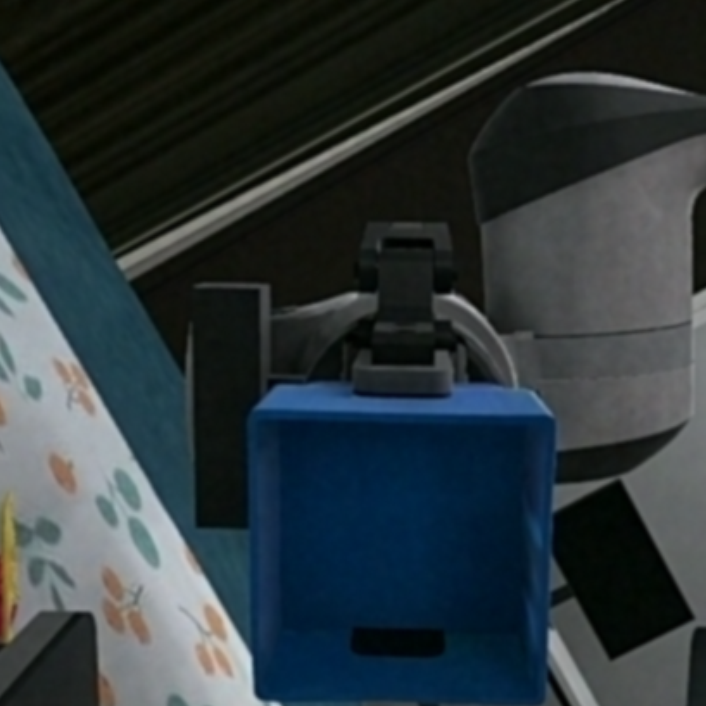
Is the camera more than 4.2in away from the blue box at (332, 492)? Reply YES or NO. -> YES
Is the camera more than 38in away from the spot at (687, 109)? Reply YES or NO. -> NO
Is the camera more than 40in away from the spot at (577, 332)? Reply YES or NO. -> NO
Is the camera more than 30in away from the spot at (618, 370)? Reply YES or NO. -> NO
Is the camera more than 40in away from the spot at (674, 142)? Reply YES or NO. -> NO
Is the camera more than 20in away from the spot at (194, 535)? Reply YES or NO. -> YES
